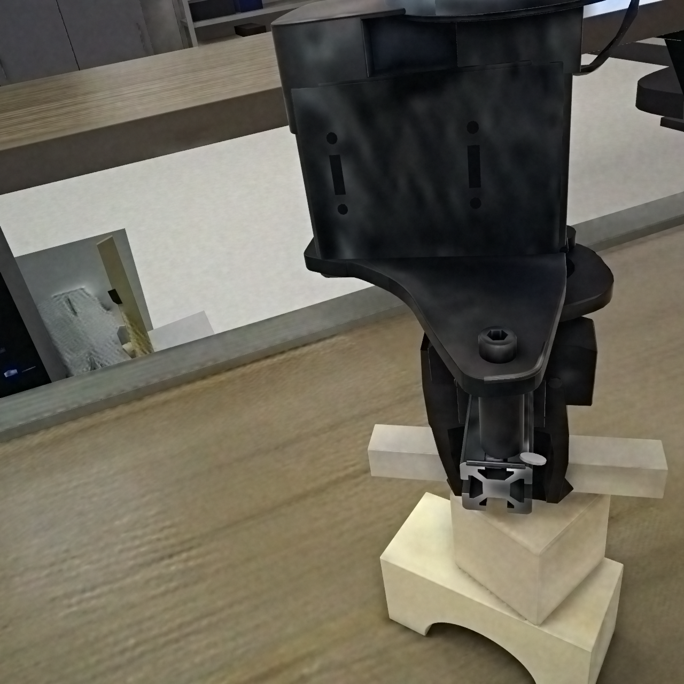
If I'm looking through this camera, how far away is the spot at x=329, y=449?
0.279 m
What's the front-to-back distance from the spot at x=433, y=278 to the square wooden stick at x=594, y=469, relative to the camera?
0.038 m
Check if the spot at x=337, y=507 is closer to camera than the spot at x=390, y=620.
No
